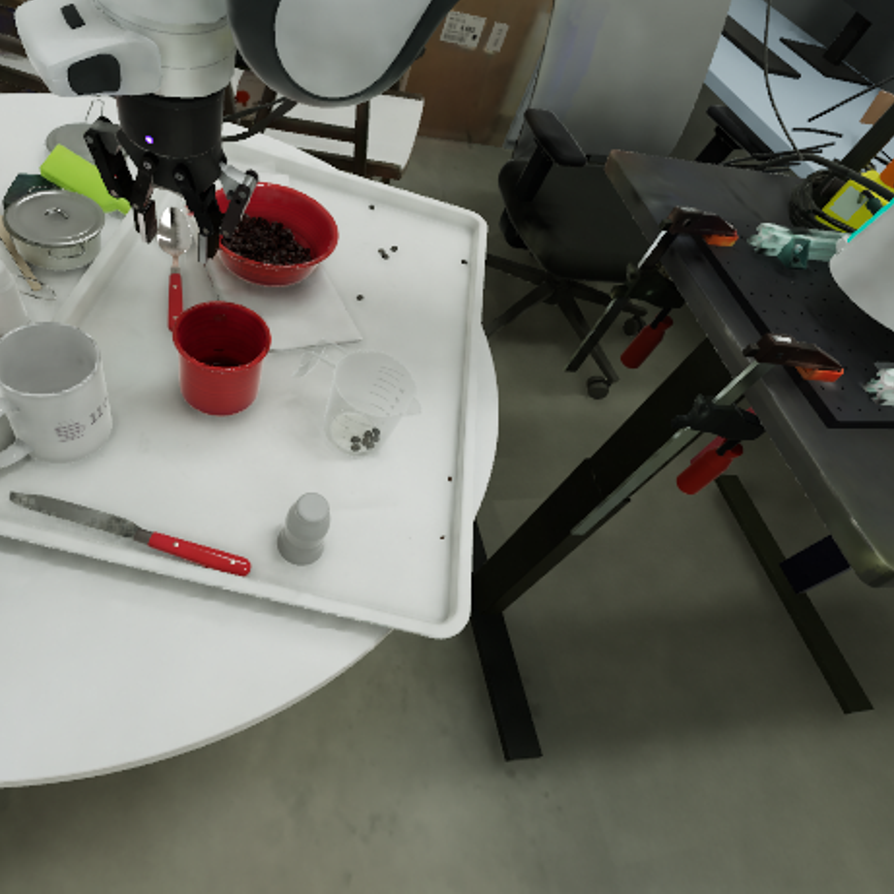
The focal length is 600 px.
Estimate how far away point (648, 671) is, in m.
1.346
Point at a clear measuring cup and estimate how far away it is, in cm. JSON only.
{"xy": [363, 429], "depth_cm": 55.8}
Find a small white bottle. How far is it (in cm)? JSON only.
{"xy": [2, 297], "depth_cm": 57.5}
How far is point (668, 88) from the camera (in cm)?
158.4
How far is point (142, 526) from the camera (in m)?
0.514
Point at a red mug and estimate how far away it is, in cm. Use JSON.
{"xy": [229, 386], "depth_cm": 56.0}
